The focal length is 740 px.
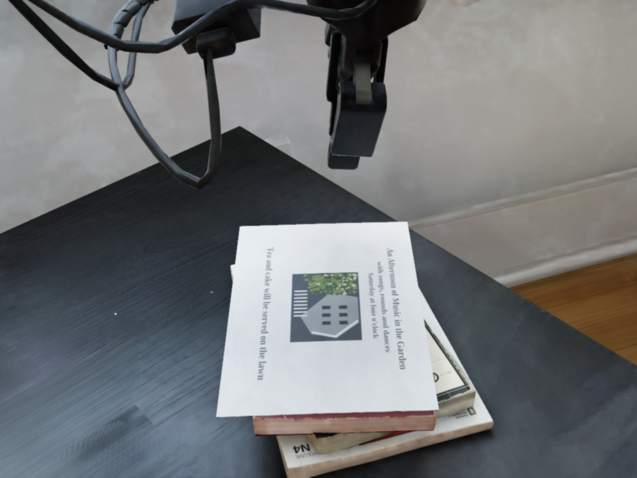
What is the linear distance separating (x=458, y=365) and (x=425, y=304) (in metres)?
0.077

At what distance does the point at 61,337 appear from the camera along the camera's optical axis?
21.43 inches

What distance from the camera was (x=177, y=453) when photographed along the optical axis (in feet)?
1.524

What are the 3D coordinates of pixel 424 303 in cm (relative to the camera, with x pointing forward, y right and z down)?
(54.8, 7.9, 4.7)

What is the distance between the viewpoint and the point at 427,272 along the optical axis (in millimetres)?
589

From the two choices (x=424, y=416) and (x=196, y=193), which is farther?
(x=196, y=193)

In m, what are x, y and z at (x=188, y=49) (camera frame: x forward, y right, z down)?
(0.361, -0.063, -0.092)

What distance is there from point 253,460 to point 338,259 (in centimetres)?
15.3

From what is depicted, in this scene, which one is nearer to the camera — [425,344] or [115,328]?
[425,344]

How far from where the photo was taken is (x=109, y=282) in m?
0.589

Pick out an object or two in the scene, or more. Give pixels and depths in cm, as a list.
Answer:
- white paper flyer (321, 339): 47.4 cm

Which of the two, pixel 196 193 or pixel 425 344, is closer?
pixel 425 344

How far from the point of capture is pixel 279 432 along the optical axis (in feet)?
1.439

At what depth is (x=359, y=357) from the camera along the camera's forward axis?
46.2 centimetres

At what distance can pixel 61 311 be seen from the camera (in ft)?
1.854

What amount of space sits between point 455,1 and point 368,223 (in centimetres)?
23.8

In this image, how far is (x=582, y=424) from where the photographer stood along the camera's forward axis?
1.550ft

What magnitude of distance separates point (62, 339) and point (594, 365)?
0.378 meters
